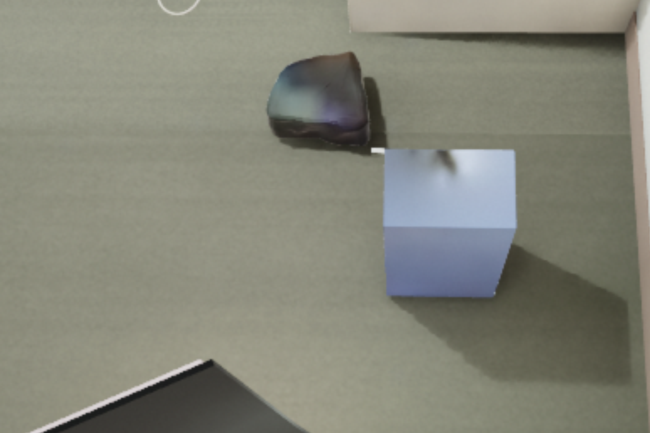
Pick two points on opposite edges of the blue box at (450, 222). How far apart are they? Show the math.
Real size ≈ 24.4 cm
Edges: (383, 222), (517, 222)
Apparent size = 517 - 383 = 134 px
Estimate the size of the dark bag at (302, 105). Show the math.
Real size ≈ 23.4 cm
Edges: (265, 111), (365, 96)
Apparent size = √((365 - 265)² + (111 - 96)²) = 101 px
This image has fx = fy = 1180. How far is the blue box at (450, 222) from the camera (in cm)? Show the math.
Depth = focal length · real size / apparent size = 1180 · 24.4 / 134 = 214.9 cm
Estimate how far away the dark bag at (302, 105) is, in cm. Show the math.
Depth = focal length · real size / apparent size = 1180 · 23.4 / 101 = 273.4 cm
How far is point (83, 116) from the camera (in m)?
2.896
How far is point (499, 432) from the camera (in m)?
2.588
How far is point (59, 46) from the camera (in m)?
2.967
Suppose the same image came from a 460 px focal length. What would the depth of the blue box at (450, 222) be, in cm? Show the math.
Depth = focal length · real size / apparent size = 460 · 24.4 / 134 = 83.8 cm
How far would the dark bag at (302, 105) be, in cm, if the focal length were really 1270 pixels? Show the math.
Depth = focal length · real size / apparent size = 1270 · 23.4 / 101 = 294.2 cm
